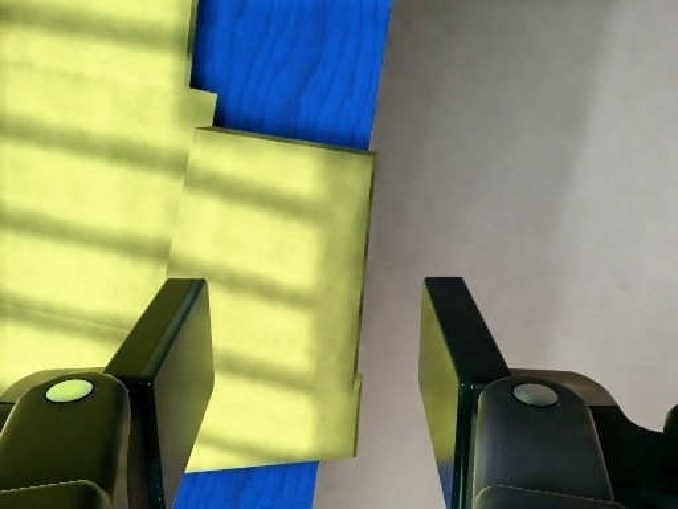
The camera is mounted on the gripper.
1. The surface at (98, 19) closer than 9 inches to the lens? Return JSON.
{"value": true}
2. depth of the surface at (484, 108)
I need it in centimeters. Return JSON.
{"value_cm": 27.8}
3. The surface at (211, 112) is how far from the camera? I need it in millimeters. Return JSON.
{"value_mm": 181}
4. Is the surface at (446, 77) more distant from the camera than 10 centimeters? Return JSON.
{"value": true}
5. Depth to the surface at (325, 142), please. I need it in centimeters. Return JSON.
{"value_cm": 18.5}
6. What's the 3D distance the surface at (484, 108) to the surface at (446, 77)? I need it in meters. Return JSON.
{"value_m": 0.020}
